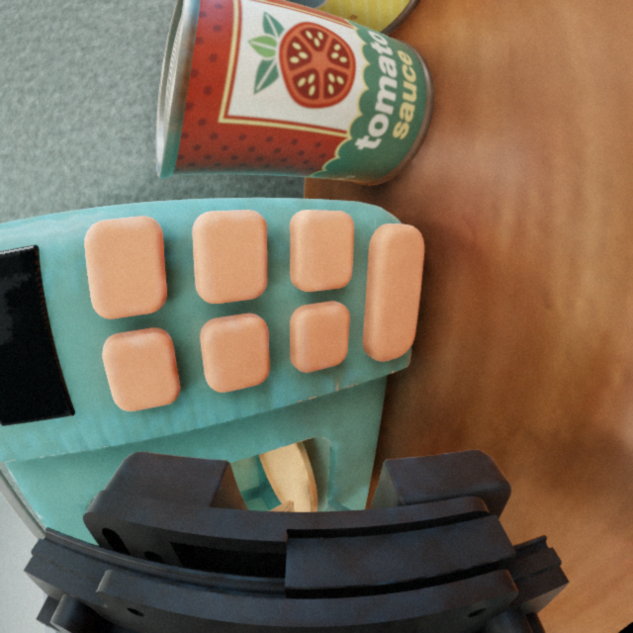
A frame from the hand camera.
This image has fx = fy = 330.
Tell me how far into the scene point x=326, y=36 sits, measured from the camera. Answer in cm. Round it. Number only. 7
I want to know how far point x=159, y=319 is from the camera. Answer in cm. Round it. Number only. 6
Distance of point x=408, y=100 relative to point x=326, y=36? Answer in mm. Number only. 34
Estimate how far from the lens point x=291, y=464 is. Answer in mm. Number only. 158
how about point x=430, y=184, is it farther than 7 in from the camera No
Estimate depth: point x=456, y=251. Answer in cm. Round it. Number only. 10
